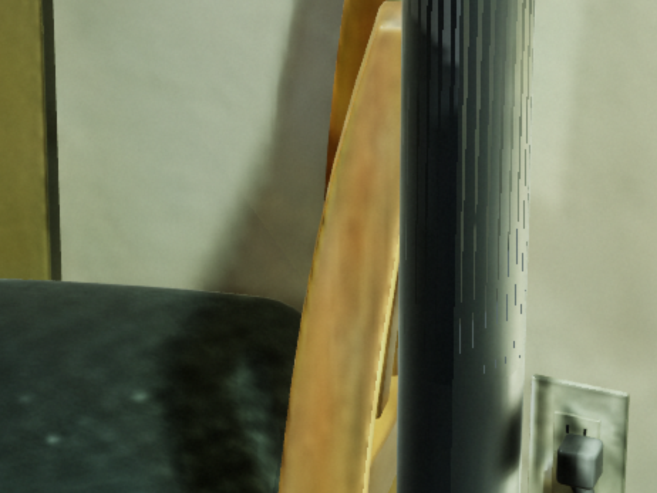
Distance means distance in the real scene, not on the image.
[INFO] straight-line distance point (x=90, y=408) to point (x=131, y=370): 5 cm
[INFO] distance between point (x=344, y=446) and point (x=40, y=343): 40 cm
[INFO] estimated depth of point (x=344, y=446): 207 cm
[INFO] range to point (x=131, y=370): 239 cm
